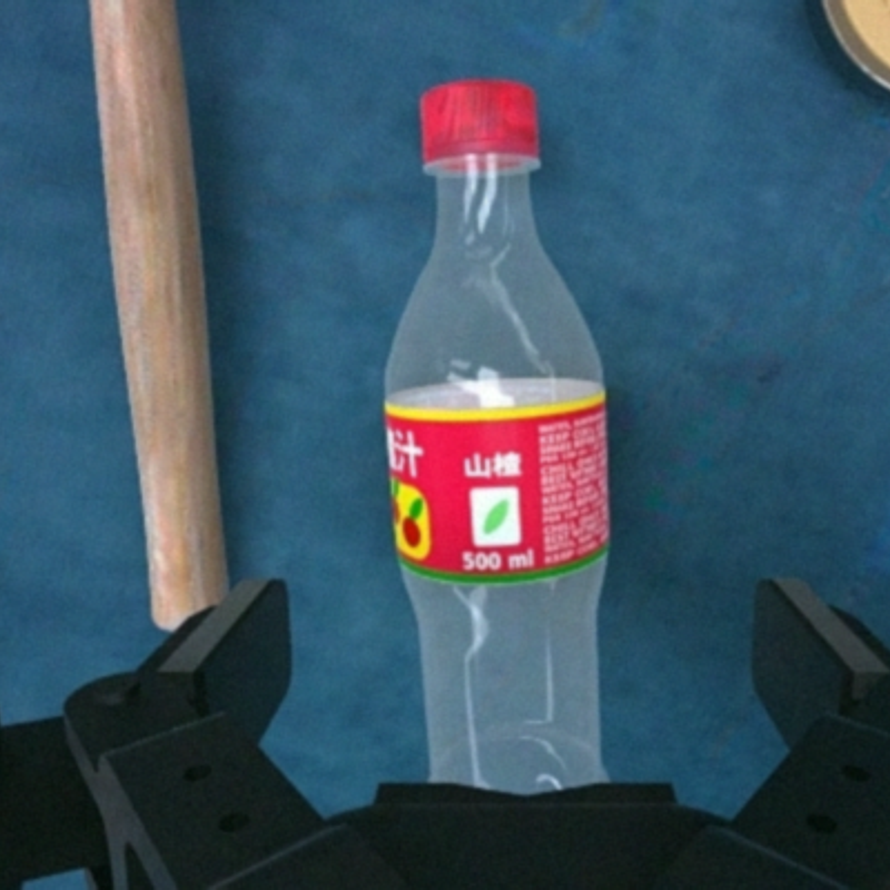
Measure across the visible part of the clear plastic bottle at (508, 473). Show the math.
Actual size ≈ 5.9 cm
Edge pixels: (391, 478), (606, 469)
Size in the image = sqrt((606 - 391)^2 + (478 - 469)^2) = 215 px
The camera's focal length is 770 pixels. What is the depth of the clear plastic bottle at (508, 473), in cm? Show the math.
Depth = focal length * actual size / size in the image = 770 * 5.9 / 215 = 21.1 cm
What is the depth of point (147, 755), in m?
0.075
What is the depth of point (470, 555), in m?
0.199
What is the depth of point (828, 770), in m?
0.072
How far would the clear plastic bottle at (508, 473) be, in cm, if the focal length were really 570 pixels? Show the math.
Depth = focal length * actual size / size in the image = 570 * 5.9 / 215 = 15.6 cm
